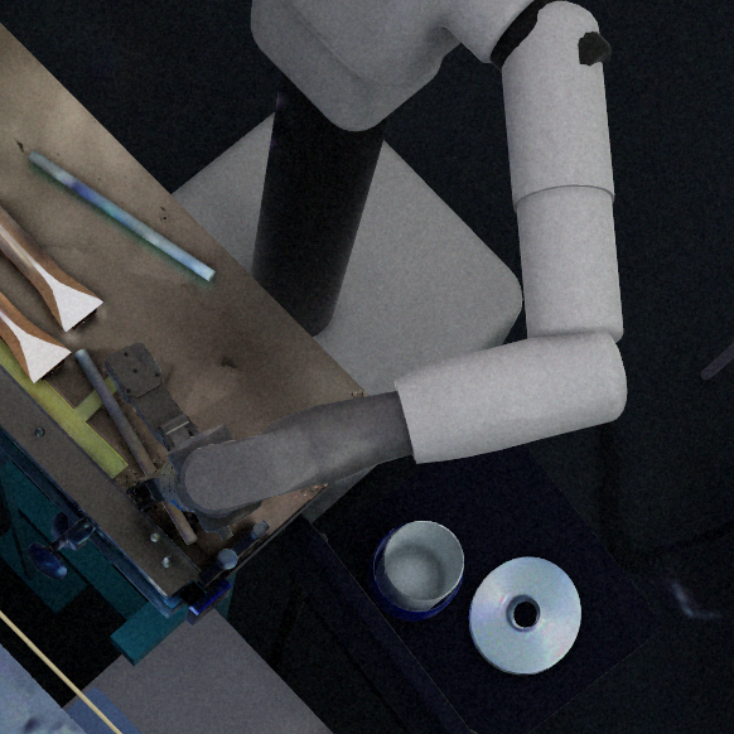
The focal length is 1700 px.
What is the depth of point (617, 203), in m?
2.892
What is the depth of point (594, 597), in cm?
222.4
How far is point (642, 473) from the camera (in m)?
2.791
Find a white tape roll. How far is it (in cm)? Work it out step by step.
Position in the image: (516, 643)
Edges: (483, 658), (566, 575)
Size in the image = sqrt((566 - 483)^2 + (658 - 575)^2) = 117 px
True size: about 15.7 cm
Depth = focal length * true size / size in the image = 1700 * 15.7 / 117 = 228.1 cm
